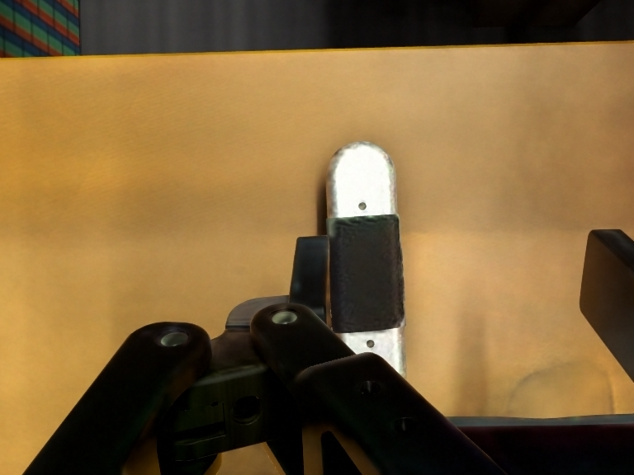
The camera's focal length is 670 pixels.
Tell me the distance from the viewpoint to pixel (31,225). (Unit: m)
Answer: The depth is 0.247 meters.
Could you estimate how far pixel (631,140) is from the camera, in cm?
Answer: That's 23.6 centimeters.
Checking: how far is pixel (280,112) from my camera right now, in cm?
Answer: It's roughly 24.2 centimeters from the lens.
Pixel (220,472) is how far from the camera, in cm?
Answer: I'd say 24.4 centimeters.
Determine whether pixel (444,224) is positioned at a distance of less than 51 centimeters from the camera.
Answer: Yes.
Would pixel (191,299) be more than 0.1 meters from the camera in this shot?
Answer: Yes.
